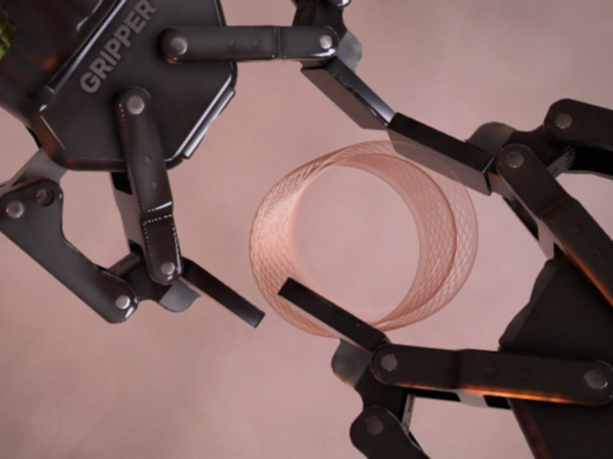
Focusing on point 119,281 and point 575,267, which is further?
point 119,281

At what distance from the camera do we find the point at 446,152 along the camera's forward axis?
0.272 metres

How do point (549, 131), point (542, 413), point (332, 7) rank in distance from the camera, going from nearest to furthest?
point (542, 413) → point (549, 131) → point (332, 7)

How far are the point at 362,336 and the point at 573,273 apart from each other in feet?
0.212

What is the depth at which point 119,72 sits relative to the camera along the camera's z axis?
27.4cm

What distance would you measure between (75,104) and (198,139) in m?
0.044

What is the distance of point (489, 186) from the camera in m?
0.279

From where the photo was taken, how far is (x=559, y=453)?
23.2 centimetres

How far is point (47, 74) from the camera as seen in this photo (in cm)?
24.8

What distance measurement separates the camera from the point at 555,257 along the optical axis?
0.832 ft

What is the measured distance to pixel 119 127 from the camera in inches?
10.79

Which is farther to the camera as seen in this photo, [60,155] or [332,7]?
[332,7]

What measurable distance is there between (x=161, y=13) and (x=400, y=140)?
0.295ft

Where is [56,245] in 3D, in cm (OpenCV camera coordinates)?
(-8.1, 0.5, 27.0)

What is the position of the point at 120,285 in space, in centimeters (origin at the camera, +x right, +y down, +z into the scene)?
(-6.3, 1.9, 28.2)

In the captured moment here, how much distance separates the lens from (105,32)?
0.886ft

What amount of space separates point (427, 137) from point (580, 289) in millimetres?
69

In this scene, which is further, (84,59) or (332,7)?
(332,7)

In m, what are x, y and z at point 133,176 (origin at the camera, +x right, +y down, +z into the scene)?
(-0.057, -0.017, 0.276)

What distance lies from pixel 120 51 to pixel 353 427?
141 millimetres

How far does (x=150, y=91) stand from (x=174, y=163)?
0.026 metres

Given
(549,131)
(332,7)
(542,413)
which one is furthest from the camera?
(332,7)

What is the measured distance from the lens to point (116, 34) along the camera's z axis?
0.272 m
